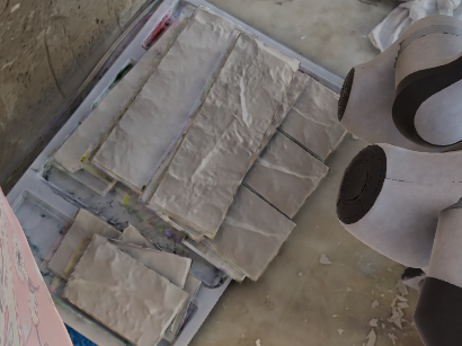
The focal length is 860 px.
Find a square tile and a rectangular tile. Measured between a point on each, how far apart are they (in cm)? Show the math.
Square tile: at (310, 123), depth ~ 126.6 cm
Rectangular tile: at (197, 160), depth ~ 119.9 cm
Offset across the image ~ 17.5 cm
Depth offset = 126.6 - 119.9 = 6.7 cm
Total distance = sqrt(offset across the image**2 + depth offset**2) = sqrt(17.5**2 + 6.7**2) = 18.7 cm
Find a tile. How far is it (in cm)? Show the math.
Pixel: (116, 277)
Edges: (77, 264), (171, 325)
Size in the image = sqrt((171 - 77)**2 + (325 - 264)**2) = 112 px
Physical size ~ 15.0 cm
Distance from the camera = focal length * physical size / size in the image = 860 * 15.0 / 112 = 115.2 cm
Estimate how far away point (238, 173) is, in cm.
120.3
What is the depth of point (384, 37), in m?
1.359
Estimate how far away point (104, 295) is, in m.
1.159
